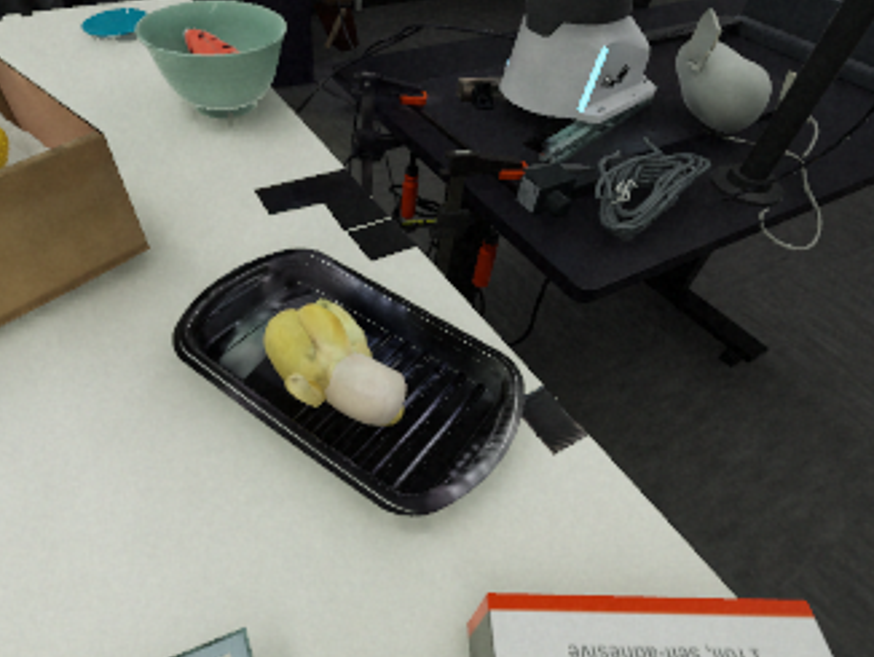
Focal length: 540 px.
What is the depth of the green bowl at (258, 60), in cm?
57.9
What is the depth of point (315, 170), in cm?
59.4
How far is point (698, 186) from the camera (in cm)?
69.8
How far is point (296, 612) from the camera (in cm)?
30.4
